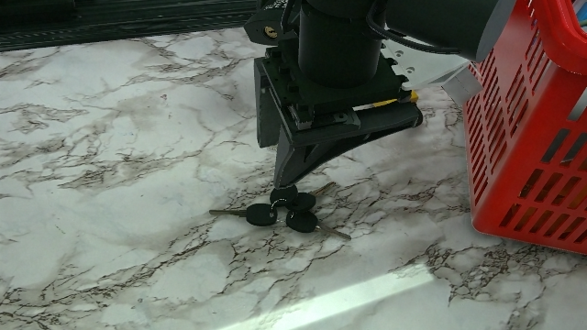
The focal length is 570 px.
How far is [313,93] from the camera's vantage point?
0.394 metres

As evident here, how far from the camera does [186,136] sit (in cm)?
58.7

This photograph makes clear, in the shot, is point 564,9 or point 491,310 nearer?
point 564,9

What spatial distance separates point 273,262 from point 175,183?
124 millimetres

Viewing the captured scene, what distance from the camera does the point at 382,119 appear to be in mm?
414

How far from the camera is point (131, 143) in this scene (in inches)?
22.43

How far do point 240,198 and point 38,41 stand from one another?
31.6 centimetres

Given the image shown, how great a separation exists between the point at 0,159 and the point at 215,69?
0.814ft

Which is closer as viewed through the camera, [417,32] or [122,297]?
[417,32]

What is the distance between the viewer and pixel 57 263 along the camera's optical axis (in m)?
0.471

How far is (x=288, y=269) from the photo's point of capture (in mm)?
498

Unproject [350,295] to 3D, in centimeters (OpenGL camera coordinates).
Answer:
(4.9, -11.2, -49.0)

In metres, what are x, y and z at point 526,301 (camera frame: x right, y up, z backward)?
(0.208, -0.121, -0.512)

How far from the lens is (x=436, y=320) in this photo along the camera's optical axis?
0.486m

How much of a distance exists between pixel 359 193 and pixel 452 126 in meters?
0.163

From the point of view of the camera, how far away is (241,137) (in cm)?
59.7
